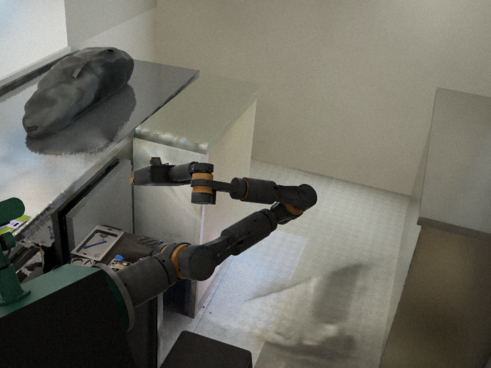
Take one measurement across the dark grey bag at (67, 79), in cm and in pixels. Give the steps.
Physical size ≈ 23.8 cm
Endpoints: (57, 63), (88, 109)
Size in pixels = √((88 − 57)² + (109 − 63)²) = 55 px
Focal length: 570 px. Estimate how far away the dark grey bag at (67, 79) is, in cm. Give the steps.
Distance from the camera = focal length × physical size / size in pixels = 570 × 23.8 / 55 = 246.7 cm
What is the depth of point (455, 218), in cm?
202.0
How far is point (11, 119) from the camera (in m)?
2.342
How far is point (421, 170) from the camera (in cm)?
295.8
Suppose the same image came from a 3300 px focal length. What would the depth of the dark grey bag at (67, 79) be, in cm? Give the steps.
Distance from the camera = focal length × physical size / size in pixels = 3300 × 23.8 / 55 = 1428.0 cm
